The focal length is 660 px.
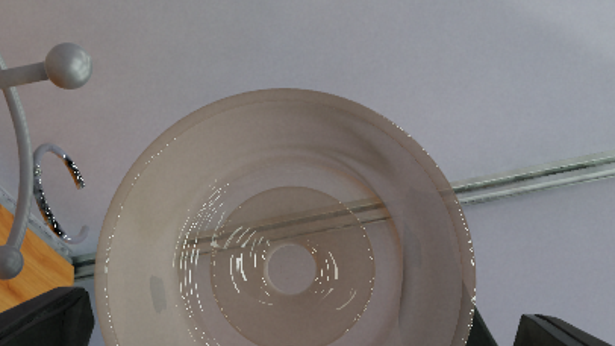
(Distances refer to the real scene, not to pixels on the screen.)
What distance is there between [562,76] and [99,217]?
592mm

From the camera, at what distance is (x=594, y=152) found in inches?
35.93

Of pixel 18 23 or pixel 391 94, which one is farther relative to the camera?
pixel 391 94

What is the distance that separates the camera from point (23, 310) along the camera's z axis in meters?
0.12

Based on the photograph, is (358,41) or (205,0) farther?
(358,41)

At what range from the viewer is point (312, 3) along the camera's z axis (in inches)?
23.56

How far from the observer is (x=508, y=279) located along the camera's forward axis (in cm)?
86.6

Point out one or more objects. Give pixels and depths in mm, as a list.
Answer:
- silver wine glass rack (58,66): 191 mm

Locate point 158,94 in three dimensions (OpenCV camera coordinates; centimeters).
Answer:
(-15.3, -8.0, 67.1)

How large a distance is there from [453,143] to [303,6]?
1.057ft

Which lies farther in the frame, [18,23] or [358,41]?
[358,41]

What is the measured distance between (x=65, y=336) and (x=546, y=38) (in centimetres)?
65.7

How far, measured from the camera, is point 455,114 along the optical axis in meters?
0.78

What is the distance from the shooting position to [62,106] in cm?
66.4

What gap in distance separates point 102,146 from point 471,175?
49.0cm

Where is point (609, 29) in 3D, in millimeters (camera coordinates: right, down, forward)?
(305, -145, 696)

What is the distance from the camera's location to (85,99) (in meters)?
0.66

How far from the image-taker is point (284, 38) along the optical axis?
2.069ft
